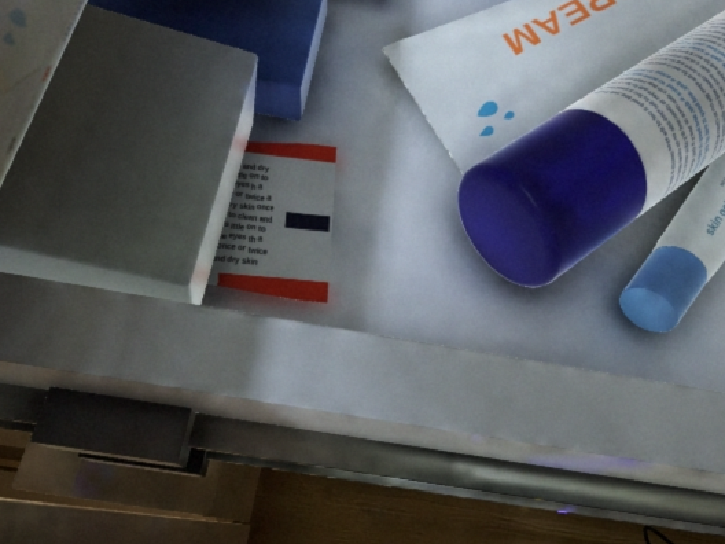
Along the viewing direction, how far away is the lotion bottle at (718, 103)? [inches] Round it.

6 inches

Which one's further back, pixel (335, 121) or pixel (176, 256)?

Pixel (335, 121)

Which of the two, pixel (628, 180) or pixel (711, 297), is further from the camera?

Pixel (711, 297)

